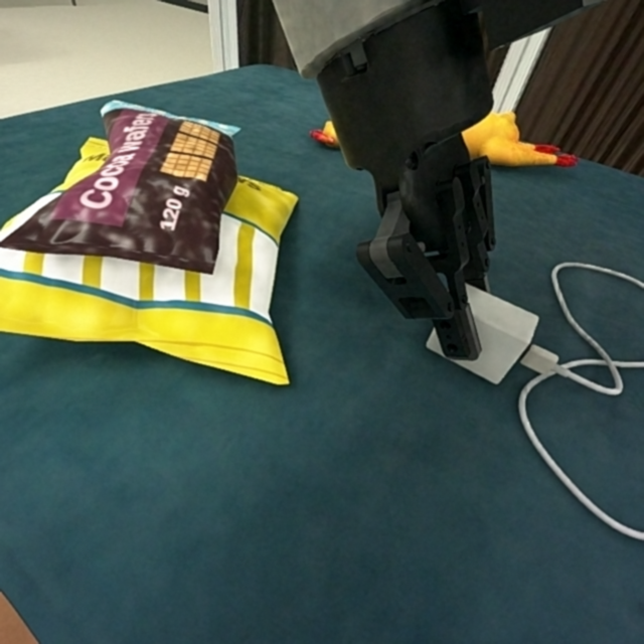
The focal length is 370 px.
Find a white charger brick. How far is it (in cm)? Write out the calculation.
Position in the image: (508, 331)
Opposite edges: (471, 371), (503, 301)
Apparent size = sqrt((503 - 471)**2 + (371 - 301)**2) = 77 px
Actual size ~ 4.8 cm
Distance from the camera = focal length * actual size / apparent size = 370 * 4.8 / 77 = 23.1 cm
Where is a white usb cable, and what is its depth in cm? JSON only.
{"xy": [597, 346], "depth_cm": 26.5}
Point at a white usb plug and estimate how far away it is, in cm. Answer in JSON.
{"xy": [540, 357], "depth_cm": 21.9}
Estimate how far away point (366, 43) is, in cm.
14.8
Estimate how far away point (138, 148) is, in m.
0.219
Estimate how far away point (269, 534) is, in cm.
16.7
